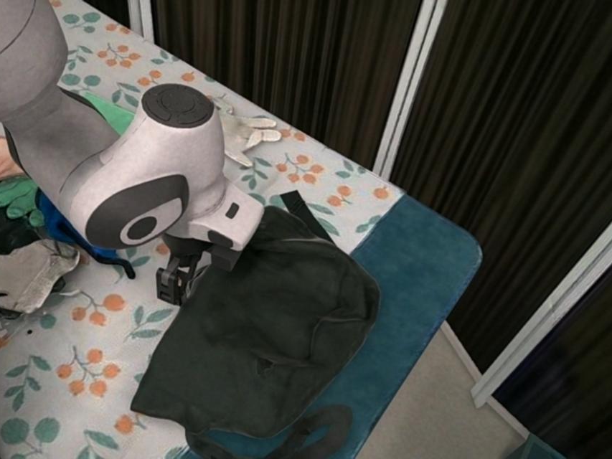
Q1. nearer the camera? the white glove at <44, 263> or the spot at pixel <582, 189>
A1. The white glove at <44, 263>.

Q2. nearer the camera? the spot at pixel <500, 325> or the spot at pixel <305, 427>
A2. The spot at pixel <305, 427>.

Q3. nearer the camera? the spot at pixel <118, 75> or the black shoulder bag at <275, 358>
A3. The black shoulder bag at <275, 358>.

Q4. How far apart, point to point, are the spot at pixel <305, 427> and the spot at pixel <175, 402>, in cm?
A4. About 17.2 cm.

Q5. The spot at pixel <175, 402> is how far from the camera, in cm?
A5. About 79.3 cm.

Q6. Work out how far the spot at pixel <136, 314> is from the camera's viewpoint. In cm, please.
A6. About 90.1 cm.

